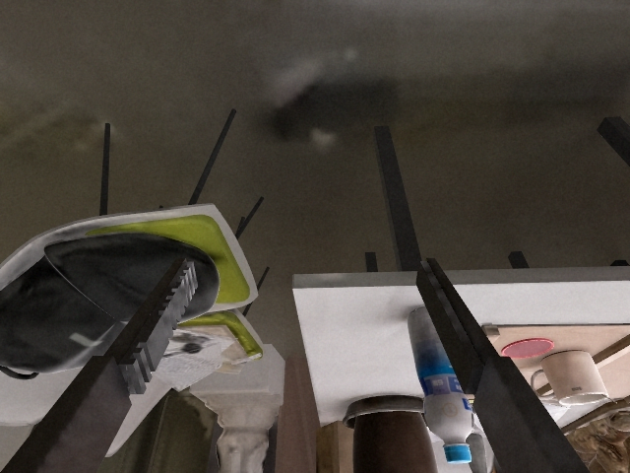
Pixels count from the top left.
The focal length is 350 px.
Need to know the nearer one: pixel x=80, y=430 or pixel x=484, y=342. pixel x=80, y=430
Need to know the nearer one: pixel x=467, y=459 or the mug at x=573, y=374. pixel x=467, y=459
Need to know the nearer one: pixel x=376, y=436 or the red disc at x=532, y=347. the red disc at x=532, y=347
Need to know the nearer one: pixel x=151, y=341 or pixel x=326, y=433. pixel x=151, y=341
Quick check: how far is the mug at x=573, y=374 from the red disc at x=532, y=347, in centimetres? approximately 8.7 cm
Not the pixel distance, the real one: how far is pixel x=151, y=341 from pixel x=621, y=388, in centimetres? approximately 118.8 cm
Report the depth value at pixel x=621, y=388. In centimetres, please. approximately 87.8 cm
